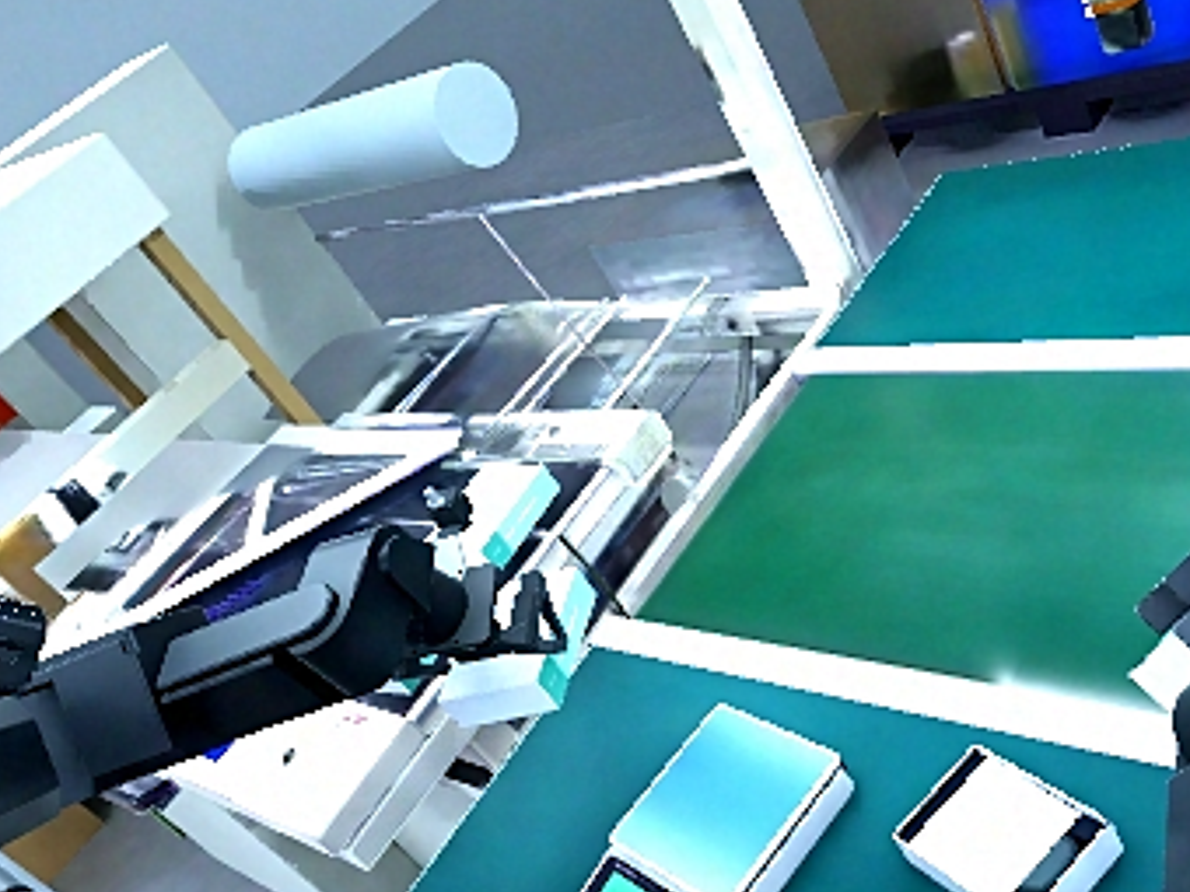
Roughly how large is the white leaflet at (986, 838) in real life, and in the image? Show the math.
Physical size: about 8.4 cm
Edges: (952, 877), (1032, 787)
Size in pixels = sqrt((1032 - 952)^2 + (877 - 787)^2) = 120 px
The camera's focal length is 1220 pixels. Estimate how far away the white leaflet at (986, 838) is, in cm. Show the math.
Distance = focal length * physical size / size in pixels = 1220 * 8.4 / 120 = 85.4 cm
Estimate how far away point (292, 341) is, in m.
2.262
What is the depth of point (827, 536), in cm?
120.0
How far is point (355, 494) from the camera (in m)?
1.478
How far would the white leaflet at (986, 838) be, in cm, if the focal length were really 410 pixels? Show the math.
Distance = focal length * physical size / size in pixels = 410 * 8.4 / 120 = 28.7 cm
